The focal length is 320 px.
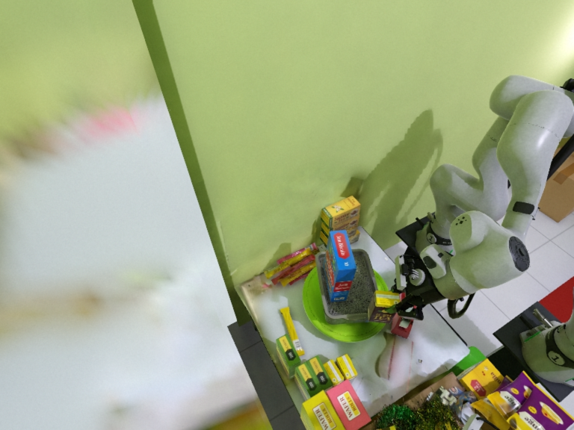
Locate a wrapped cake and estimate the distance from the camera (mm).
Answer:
(508,395), 832 mm

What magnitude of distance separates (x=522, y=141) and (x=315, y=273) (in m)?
0.751

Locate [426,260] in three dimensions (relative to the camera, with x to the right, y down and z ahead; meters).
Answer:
(0.320, 0.106, 0.743)

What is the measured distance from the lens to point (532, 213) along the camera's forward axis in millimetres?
742

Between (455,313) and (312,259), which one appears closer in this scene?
(455,313)

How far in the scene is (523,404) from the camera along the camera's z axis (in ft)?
2.645

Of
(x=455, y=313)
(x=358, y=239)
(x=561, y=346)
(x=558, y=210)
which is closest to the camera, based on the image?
(x=455, y=313)

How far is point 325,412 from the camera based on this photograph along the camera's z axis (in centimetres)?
79.0

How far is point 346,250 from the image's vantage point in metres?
0.925

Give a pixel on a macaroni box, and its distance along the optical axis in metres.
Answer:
[291, 357], 0.942 metres

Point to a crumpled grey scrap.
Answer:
[467,411]

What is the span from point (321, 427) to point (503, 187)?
2.791 ft

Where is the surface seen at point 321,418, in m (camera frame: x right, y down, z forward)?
(0.082, 0.493, 0.783)

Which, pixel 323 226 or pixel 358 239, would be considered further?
pixel 358 239

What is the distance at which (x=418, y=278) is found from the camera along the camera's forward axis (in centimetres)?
75.3

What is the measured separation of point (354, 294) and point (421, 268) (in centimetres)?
33.1

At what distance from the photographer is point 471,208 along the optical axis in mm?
1032

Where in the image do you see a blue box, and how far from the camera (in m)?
[338,248], 0.930 m

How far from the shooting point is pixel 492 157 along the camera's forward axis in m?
0.952

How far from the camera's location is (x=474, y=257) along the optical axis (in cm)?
66.8

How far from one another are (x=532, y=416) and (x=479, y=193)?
1.957 ft
